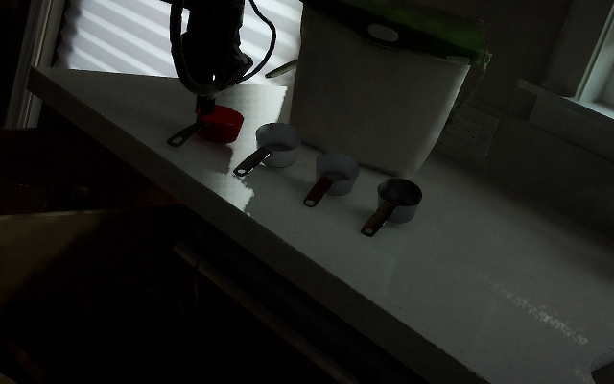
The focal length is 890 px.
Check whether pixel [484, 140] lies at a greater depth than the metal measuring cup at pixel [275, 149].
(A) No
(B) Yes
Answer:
B
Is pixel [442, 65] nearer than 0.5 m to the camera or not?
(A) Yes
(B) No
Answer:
B
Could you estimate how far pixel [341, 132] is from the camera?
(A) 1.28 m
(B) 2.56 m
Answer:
A
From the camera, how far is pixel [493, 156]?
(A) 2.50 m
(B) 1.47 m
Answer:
B
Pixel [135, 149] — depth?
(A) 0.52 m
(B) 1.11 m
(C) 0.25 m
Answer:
B
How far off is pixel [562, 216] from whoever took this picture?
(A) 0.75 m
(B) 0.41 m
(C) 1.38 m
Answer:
C
